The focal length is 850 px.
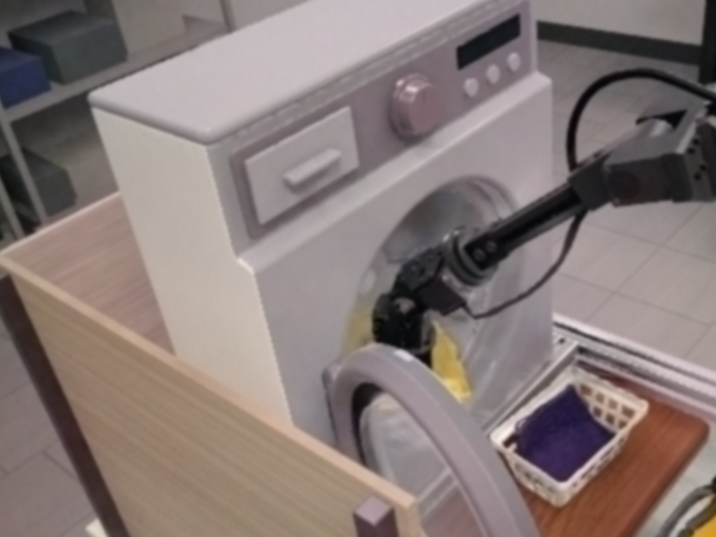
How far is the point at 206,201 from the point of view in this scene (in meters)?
0.59

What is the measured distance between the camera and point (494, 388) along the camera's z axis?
0.90m

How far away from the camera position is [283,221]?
2.030ft

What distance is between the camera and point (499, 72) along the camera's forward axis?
0.75 m

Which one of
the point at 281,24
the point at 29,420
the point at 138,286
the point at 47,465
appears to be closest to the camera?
the point at 281,24

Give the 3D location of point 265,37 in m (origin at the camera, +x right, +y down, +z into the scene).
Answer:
(-0.073, -0.184, 0.691)

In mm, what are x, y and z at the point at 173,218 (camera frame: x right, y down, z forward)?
(-135, -37, 636)

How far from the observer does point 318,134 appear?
0.61 m

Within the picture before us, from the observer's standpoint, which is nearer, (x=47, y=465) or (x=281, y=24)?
(x=281, y=24)

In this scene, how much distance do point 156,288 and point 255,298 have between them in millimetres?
148

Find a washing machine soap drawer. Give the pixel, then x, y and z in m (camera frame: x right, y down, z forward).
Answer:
[296,158], at (-0.042, -0.077, 0.604)

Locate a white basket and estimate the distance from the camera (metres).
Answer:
(589, 380), 0.919 metres

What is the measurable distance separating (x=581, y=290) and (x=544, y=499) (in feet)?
5.90

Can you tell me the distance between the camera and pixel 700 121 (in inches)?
19.24

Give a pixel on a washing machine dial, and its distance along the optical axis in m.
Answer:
[414,112], 0.659 m

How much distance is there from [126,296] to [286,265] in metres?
0.43

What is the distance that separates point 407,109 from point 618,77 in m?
0.19

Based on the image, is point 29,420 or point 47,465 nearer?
point 47,465

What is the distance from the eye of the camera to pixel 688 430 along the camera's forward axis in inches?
35.83

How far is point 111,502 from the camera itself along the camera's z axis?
1.02m
